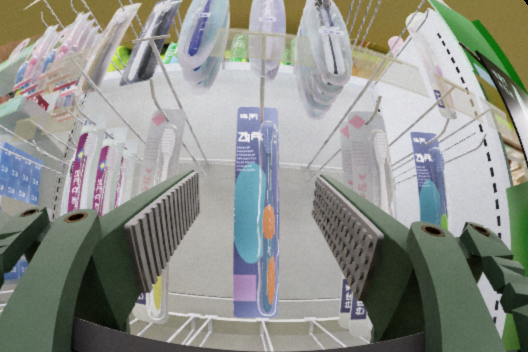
[request] How much jaw opening does the blue pack located at [255, 146] require?
[reply] The real-world width of the blue pack located at [255, 146] is close to 4.5 cm.
[request] Please tell me the depth of the blue pack located at [255, 146] as seen from the camera.
[reply] The camera's distance to the blue pack located at [255, 146] comes out to 23.3 cm.
